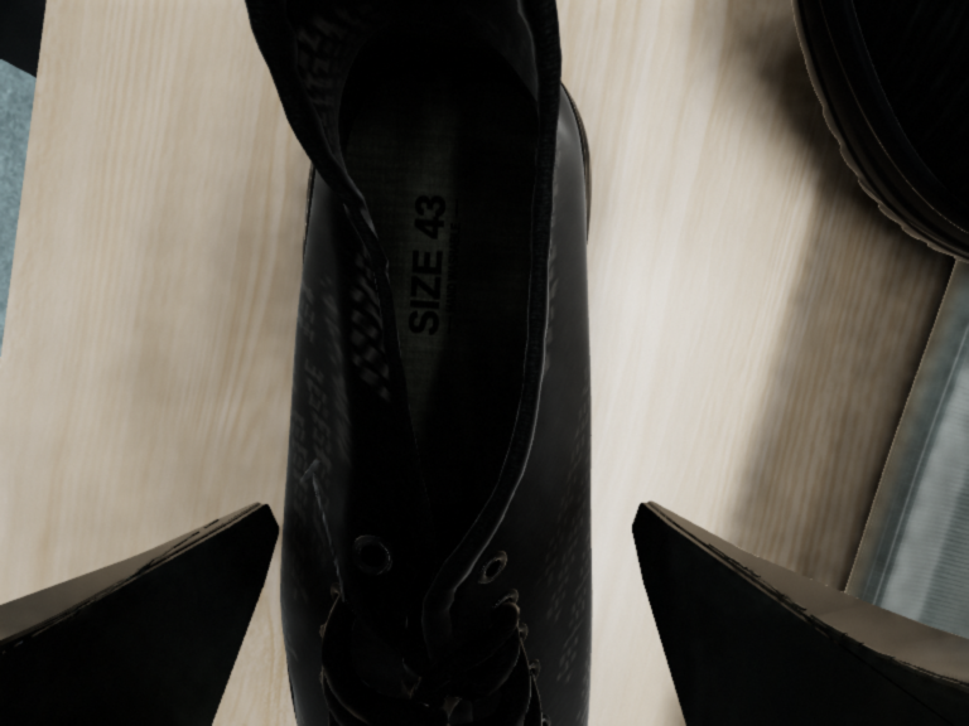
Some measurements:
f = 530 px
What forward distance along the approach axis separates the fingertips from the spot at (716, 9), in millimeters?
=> 138 mm
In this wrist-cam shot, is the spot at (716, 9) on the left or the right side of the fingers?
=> right
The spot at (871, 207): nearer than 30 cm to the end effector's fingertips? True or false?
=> true
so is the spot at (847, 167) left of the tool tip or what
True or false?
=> false
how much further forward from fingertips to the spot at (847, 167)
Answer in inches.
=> 4.2 in
